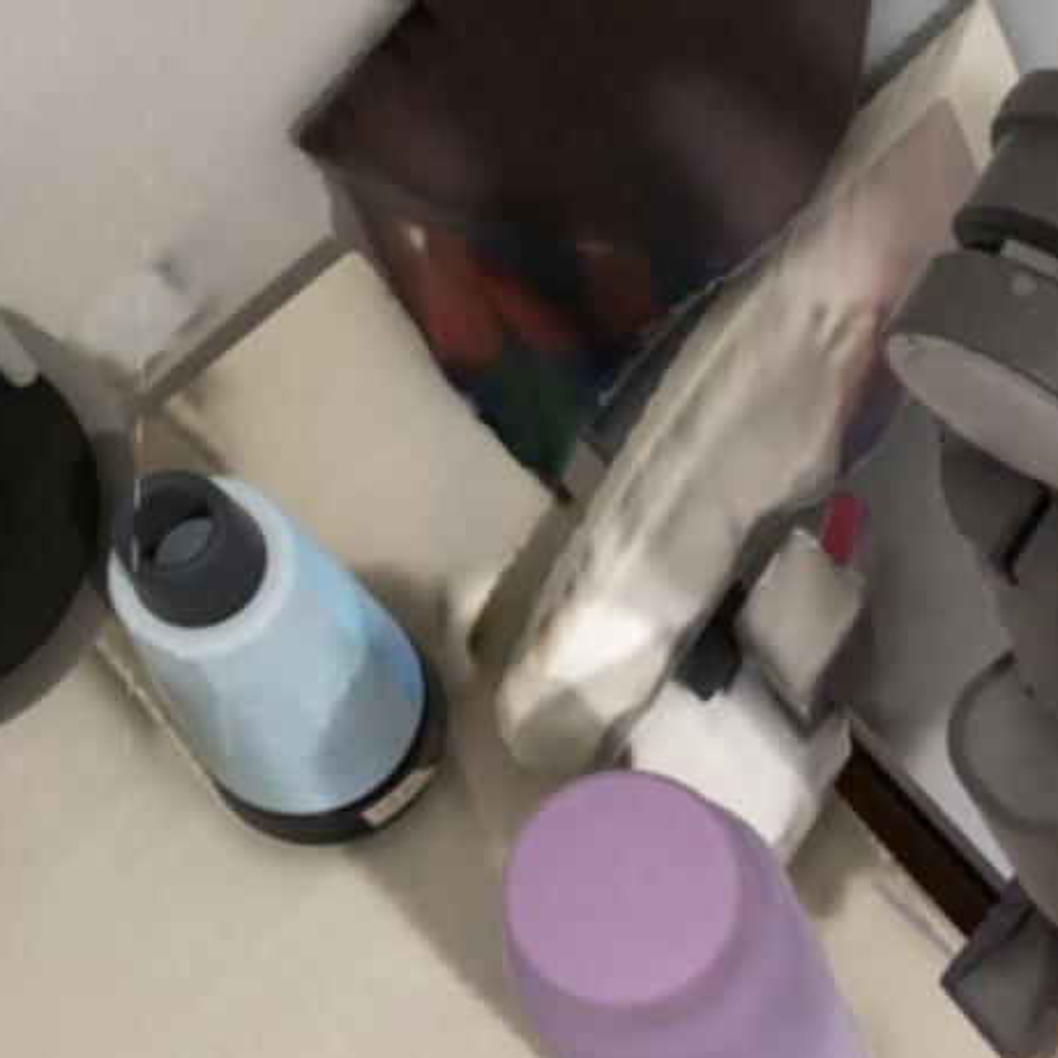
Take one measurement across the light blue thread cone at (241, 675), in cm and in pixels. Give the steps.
Real size ≈ 6.4 cm
Endpoints: (184, 733), (346, 571)
Size in pixels = √((346 - 184)² + (733 - 571)²) = 229 px
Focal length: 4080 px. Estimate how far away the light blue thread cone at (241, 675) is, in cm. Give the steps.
Distance = focal length · real size / size in pixels = 4080 · 6.4 / 229 = 114.0 cm
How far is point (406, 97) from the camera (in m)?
1.149
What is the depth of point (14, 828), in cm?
118.2
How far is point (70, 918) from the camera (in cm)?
117.2
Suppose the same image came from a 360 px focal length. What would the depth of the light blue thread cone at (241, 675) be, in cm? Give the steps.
Distance = focal length · real size / size in pixels = 360 · 6.4 / 229 = 10.1 cm
